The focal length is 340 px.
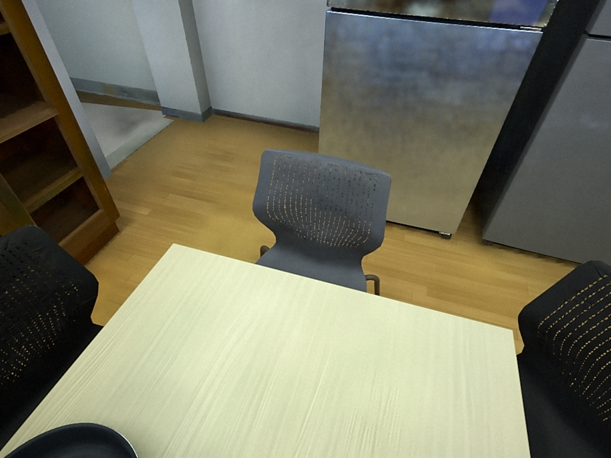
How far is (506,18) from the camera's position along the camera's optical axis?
125.0 centimetres

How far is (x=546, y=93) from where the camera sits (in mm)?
1499

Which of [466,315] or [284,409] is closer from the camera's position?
[284,409]

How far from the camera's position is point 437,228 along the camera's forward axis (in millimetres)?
1937

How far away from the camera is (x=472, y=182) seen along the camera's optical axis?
1.703 m

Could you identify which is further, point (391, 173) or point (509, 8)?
point (391, 173)

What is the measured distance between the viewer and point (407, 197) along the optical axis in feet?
6.120

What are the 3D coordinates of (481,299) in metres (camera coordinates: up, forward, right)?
(-0.346, 1.701, 0.871)

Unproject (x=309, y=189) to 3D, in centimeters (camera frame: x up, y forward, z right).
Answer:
(13.0, 114.4, 1.5)

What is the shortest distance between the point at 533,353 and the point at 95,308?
176.5 cm

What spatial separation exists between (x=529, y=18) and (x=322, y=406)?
1.455 meters

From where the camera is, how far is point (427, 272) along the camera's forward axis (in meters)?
1.815

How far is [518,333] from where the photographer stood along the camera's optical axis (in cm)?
156.8

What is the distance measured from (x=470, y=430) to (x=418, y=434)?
99mm

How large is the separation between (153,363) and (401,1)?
1466 millimetres

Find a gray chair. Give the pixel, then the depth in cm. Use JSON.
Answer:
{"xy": [343, 263], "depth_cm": 129.7}

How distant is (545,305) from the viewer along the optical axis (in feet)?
2.855
